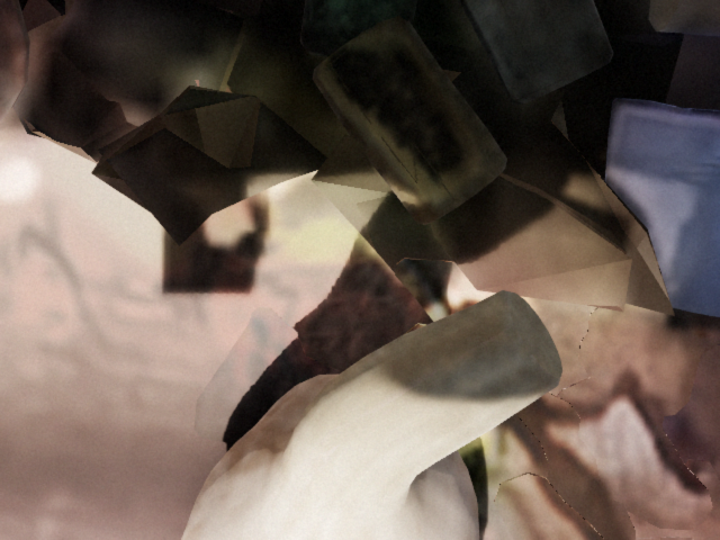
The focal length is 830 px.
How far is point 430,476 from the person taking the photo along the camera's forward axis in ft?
0.372

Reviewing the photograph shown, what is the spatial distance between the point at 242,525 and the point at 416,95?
0.063 metres

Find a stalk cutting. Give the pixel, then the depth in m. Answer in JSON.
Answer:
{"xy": [422, 119], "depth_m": 0.118}

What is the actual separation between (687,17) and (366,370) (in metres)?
0.067

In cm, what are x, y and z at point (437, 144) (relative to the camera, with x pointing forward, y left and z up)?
(11.9, -1.1, 1.8)

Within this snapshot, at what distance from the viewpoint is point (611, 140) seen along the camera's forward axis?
0.125 metres

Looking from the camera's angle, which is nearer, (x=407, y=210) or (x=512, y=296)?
(x=512, y=296)

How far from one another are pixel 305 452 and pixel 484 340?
25 millimetres

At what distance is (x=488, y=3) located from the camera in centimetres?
11.9

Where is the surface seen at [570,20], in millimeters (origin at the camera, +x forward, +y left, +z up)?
(117, -30, 35)

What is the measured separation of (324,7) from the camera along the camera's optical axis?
0.118 metres

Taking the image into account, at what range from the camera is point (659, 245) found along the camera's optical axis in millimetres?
131

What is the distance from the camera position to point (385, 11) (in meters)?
0.118

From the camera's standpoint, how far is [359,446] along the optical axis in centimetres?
9.6

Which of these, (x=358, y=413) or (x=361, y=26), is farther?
(x=361, y=26)

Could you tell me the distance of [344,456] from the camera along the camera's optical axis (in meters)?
0.096
